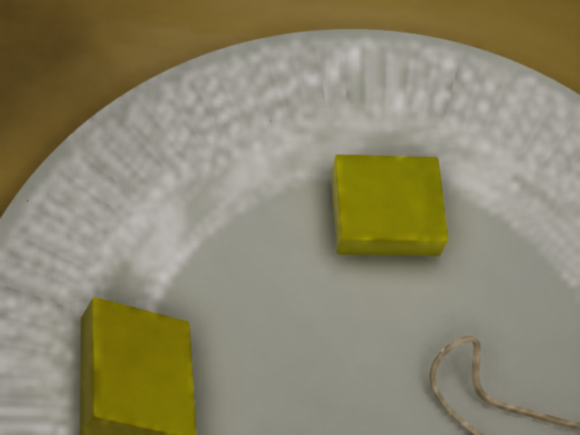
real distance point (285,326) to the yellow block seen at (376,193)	47 mm
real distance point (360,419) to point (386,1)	149 mm
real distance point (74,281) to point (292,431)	71 mm
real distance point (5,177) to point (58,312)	54 mm
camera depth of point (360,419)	272 mm
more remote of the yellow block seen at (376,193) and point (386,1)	point (386,1)
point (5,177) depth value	298 mm
